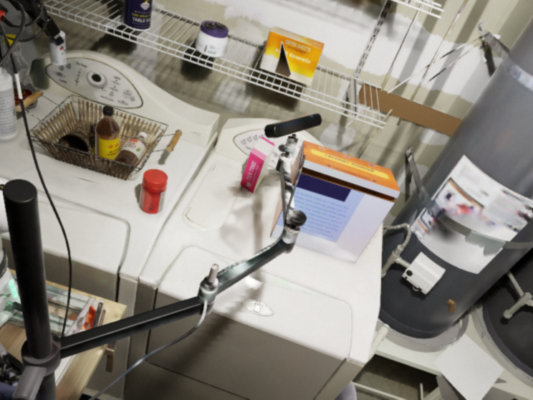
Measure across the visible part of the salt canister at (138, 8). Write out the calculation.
True size ≈ 8.5 cm
Edges: (123, 7), (151, 9)
Size in pixels = √((151 − 123)² + (9 − 7)²) = 28 px
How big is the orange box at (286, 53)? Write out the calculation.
True size ≈ 17.9 cm
Edges: (265, 46), (317, 64)
Size in pixels = √((317 − 265)² + (64 − 46)²) = 55 px
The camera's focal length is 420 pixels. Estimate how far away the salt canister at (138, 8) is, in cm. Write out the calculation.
Depth = focal length × true size / size in pixels = 420 × 8.5 / 28 = 127.5 cm
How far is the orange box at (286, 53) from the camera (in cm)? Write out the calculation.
Depth = focal length × true size / size in pixels = 420 × 17.9 / 55 = 136.7 cm
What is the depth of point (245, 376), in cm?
133.6
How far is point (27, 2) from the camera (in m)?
1.029
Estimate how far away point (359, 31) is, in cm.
155.7
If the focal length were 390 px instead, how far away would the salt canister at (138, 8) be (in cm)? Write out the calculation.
Depth = focal length × true size / size in pixels = 390 × 8.5 / 28 = 118.4 cm
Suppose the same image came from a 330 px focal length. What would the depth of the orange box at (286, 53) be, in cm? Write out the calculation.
Depth = focal length × true size / size in pixels = 330 × 17.9 / 55 = 107.4 cm
